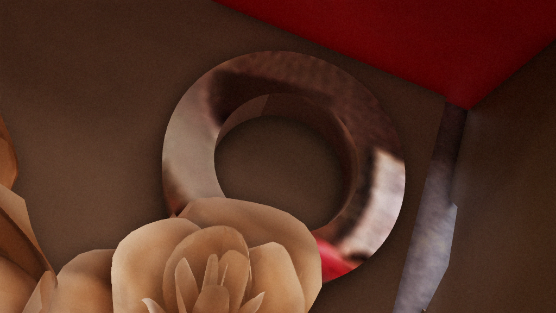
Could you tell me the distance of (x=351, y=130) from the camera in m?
0.196

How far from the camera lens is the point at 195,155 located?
182 mm

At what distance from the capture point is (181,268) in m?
0.148

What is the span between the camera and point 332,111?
19.7 cm

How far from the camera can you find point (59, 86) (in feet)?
0.659

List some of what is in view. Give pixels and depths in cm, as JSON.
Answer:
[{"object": "tape roll", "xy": [365, 163], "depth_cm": 19.2}]

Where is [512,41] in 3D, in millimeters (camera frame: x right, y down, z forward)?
(77, -38, 190)

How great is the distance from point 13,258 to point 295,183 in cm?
9.4

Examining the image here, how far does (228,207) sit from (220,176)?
0.096ft

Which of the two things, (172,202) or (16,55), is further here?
(16,55)

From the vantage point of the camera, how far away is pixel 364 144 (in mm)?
195

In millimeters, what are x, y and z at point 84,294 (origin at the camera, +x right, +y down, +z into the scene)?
(-49, 35, 148)

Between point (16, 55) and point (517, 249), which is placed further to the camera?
point (16, 55)

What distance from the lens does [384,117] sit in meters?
0.200

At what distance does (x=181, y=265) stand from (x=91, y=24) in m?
0.108

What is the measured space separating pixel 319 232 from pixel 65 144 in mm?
90

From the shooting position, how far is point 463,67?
0.210 m

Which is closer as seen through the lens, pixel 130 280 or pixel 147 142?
pixel 130 280
